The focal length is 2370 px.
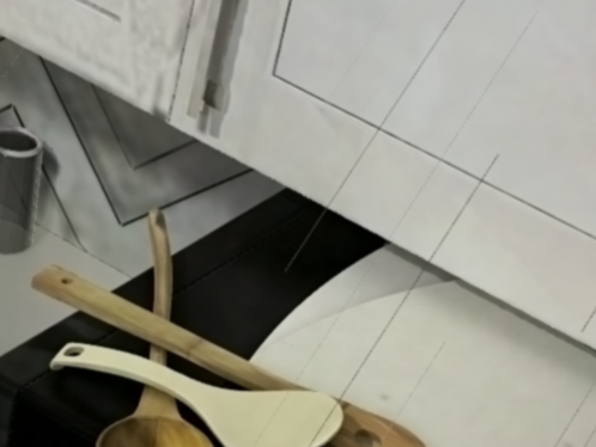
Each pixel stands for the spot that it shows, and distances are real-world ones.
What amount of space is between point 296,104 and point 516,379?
25.7 centimetres

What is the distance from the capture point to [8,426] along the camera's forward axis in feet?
5.006

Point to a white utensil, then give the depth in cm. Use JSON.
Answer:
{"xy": [243, 423], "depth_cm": 148.5}

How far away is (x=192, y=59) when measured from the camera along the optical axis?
1.732 metres

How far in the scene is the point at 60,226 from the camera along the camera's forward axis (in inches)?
91.23

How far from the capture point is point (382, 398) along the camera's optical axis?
155.1 cm

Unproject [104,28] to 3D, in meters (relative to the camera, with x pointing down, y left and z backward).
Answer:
(-0.146, 0.144, -1.770)

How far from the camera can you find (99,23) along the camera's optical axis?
177.1cm

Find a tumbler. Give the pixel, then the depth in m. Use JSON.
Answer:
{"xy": [1, 204], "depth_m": 2.246}

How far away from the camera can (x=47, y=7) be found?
1796mm

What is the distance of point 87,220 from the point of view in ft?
7.526

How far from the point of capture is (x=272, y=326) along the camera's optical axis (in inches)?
64.32

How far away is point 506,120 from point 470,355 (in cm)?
16.3

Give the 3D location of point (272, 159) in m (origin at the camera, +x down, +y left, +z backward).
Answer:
(-0.046, 0.019, -1.719)

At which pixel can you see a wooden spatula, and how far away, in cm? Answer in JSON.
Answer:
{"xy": [107, 306], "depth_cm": 156.0}
